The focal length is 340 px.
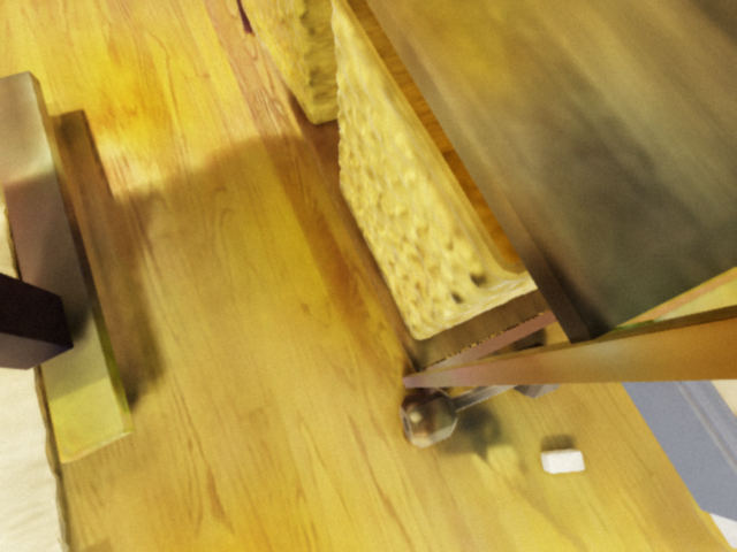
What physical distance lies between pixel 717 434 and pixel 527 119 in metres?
0.57

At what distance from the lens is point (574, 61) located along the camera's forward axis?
19.5 cm

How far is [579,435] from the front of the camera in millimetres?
566

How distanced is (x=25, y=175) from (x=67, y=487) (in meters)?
0.48

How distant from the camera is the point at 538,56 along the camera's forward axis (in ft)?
0.64

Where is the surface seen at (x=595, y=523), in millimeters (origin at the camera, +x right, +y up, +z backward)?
(353, -386, -525)

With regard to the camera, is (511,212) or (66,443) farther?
(66,443)

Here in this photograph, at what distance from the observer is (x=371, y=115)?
31.5cm

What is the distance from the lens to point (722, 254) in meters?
0.16

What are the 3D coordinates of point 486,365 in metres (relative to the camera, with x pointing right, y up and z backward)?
(0.083, -0.063, -0.238)

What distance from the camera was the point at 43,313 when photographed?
1.391 feet

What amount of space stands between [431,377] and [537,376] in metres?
0.21

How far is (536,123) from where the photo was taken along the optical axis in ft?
0.58

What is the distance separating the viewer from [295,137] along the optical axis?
716 millimetres

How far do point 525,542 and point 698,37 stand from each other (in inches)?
24.68

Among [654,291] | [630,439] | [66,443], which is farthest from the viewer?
[630,439]

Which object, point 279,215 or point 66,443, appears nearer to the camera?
point 66,443
